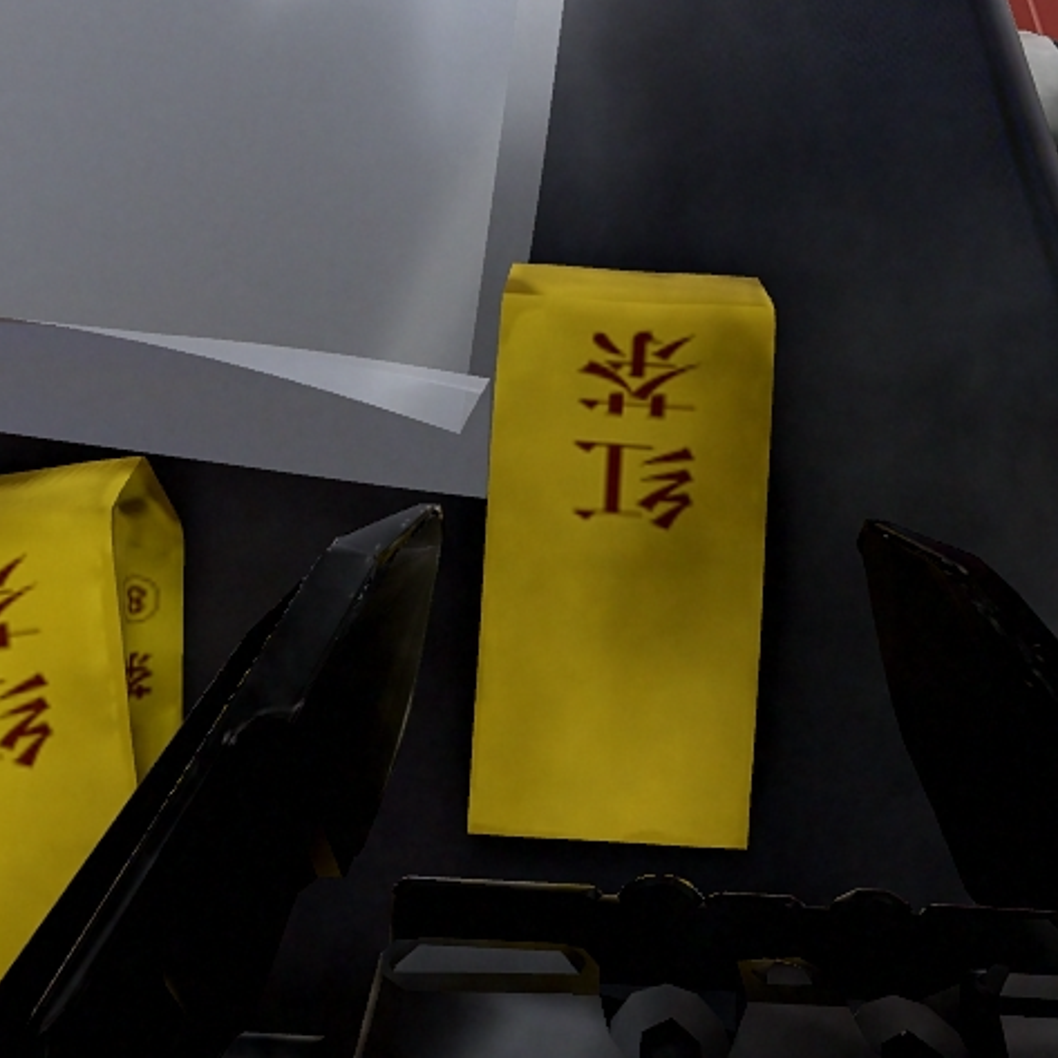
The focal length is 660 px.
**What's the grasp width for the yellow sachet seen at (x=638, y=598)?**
5.7 cm.

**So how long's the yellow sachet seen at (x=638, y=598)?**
11.9 cm.

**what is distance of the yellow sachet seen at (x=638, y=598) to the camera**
13.3 cm.

